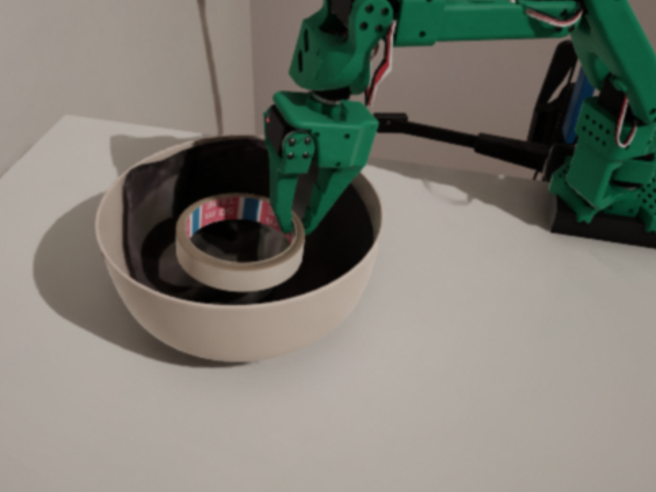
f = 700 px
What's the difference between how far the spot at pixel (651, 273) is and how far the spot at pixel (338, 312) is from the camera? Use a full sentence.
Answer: The depth offset of the spot at pixel (651, 273) relative to the spot at pixel (338, 312) is 0.129 m.
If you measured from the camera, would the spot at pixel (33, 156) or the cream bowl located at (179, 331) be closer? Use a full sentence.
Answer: Between the spot at pixel (33, 156) and the cream bowl located at (179, 331), the one closer to the camera is the cream bowl located at (179, 331).
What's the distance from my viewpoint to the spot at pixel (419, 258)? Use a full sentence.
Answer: The spot at pixel (419, 258) sits 0.589 m from the camera.
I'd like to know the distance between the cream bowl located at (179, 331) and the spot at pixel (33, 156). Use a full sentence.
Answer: The actual distance between the cream bowl located at (179, 331) and the spot at pixel (33, 156) is close to 0.356 m.
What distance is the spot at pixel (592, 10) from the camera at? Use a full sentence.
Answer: Along the camera's viewing axis, the spot at pixel (592, 10) is 0.452 m out.
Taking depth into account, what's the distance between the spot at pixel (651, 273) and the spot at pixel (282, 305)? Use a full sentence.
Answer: Measured point to point, the spot at pixel (651, 273) and the spot at pixel (282, 305) are 0.340 m apart.
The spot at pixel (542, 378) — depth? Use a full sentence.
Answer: In this image, the depth of the spot at pixel (542, 378) is roughly 0.492 m.
